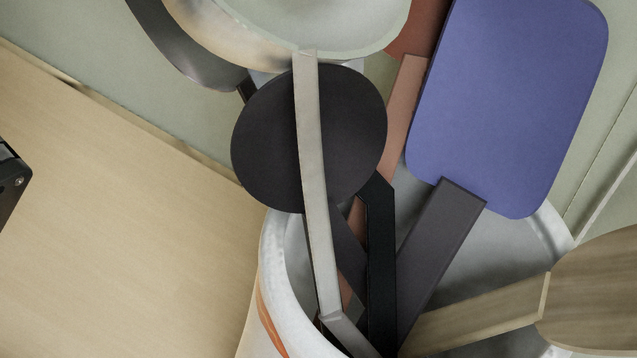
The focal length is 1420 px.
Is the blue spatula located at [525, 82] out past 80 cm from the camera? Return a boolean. false
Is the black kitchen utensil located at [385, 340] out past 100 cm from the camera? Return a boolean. false
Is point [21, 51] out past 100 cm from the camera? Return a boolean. false
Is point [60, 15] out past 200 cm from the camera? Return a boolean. false
